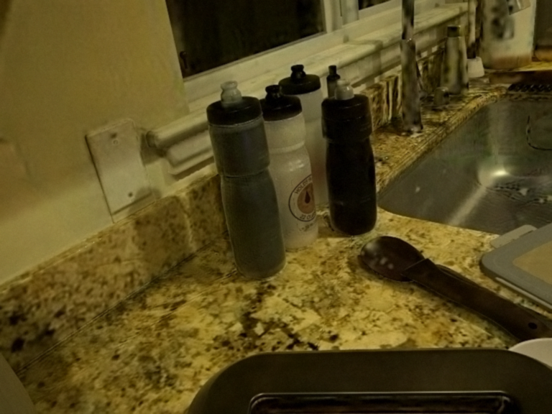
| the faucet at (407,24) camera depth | 1.025 meters. |
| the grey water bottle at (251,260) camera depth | 0.651 meters. |
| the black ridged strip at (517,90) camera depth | 1.251 meters. |
